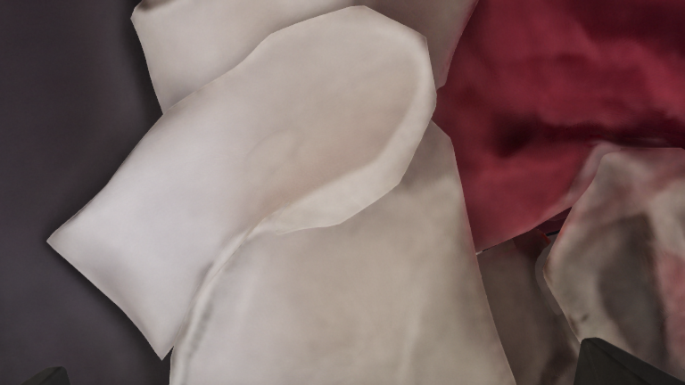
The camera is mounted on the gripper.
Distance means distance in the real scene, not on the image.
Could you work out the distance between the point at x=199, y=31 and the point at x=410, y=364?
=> Straight line: 12.5 cm.
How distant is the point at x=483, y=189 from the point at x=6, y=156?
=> Best guess: 13.7 cm.
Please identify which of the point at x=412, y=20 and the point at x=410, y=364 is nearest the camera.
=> The point at x=412, y=20 is closer.
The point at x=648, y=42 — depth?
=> Around 17.7 cm.
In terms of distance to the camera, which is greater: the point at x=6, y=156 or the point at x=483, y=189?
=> The point at x=483, y=189 sits farther back.
